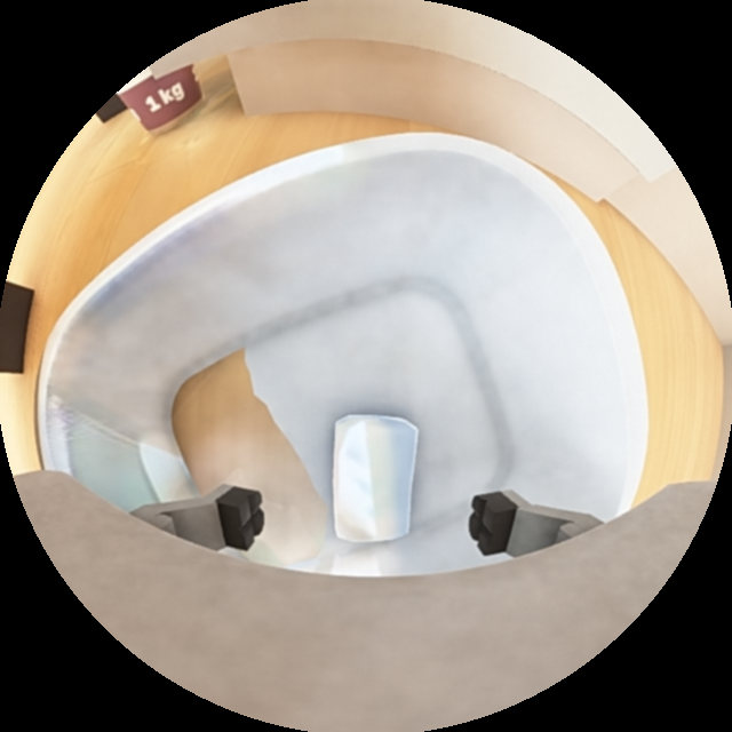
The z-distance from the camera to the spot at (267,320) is 16.9 cm.
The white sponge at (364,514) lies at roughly 14.4 cm from the camera.
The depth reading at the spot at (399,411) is 18.2 cm.
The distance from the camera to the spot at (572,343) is 10.9 cm.
